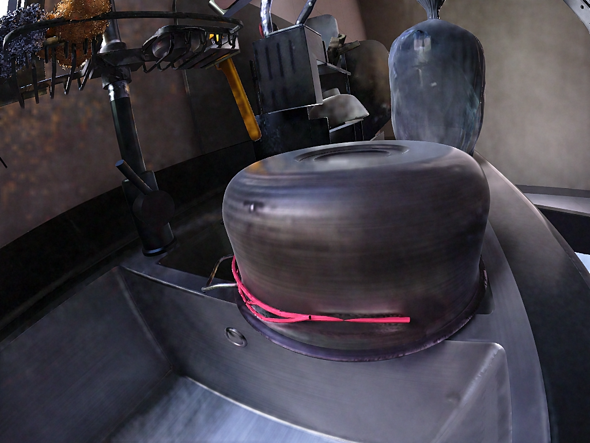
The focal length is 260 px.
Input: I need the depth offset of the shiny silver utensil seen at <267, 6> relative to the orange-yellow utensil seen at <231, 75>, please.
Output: 6.7 centimetres
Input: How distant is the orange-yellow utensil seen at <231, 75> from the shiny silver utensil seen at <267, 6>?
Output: 22.4 centimetres
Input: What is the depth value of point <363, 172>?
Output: 12.1 centimetres
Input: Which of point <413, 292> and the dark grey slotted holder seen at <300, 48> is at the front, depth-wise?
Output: point <413, 292>
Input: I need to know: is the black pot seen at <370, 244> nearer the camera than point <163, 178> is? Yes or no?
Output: yes
